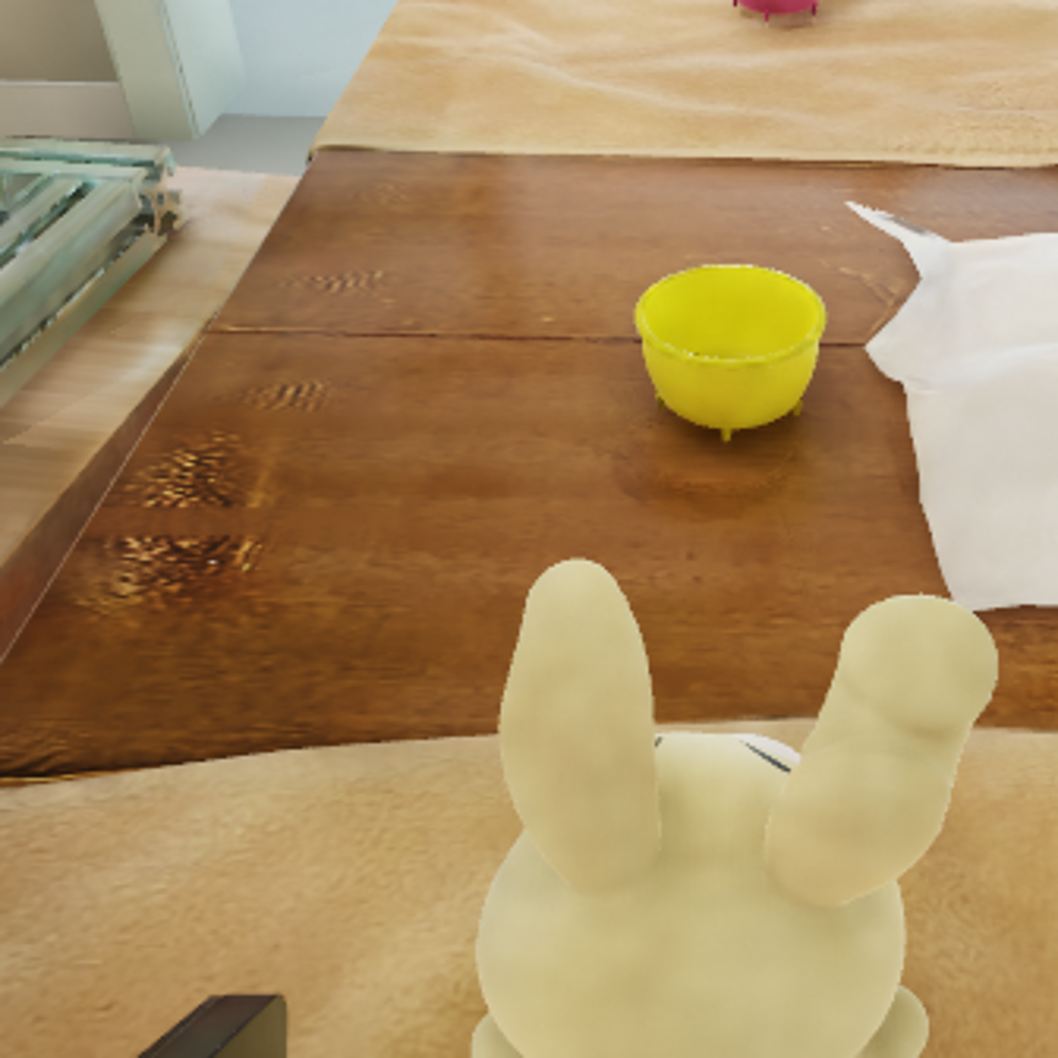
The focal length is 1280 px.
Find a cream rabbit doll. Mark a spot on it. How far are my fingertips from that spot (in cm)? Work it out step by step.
Where the fingertips would meet: at (710, 1047), depth ≈ 13.9 cm
Cream rabbit doll: at (675, 880), depth ≈ 16.6 cm
Ahead = object depth − fingertip depth = 16.6 − 13.9 = 2.7 cm
Right of the fingertips ≈ -0.4 cm
Down from the fingertips ≈ -0.9 cm
Total distance = √(ahead² + right² + down²) = √(2.7² + (-0.4)² + (-0.9)²) = 2.9 cm
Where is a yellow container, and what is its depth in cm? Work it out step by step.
Pixel: (694, 335)
Edge pixels: (642, 352), (817, 352)
Apparent span = 817 − 642 = 175 px
Real span ≈ 5.5 cm
Distance from the camera = focal length × real span ÷ apparent span = 1280 × 5.5 ÷ 175 = 40.2 cm
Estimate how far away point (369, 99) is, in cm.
61.8
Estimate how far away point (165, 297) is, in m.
0.574
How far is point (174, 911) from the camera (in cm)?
27.2
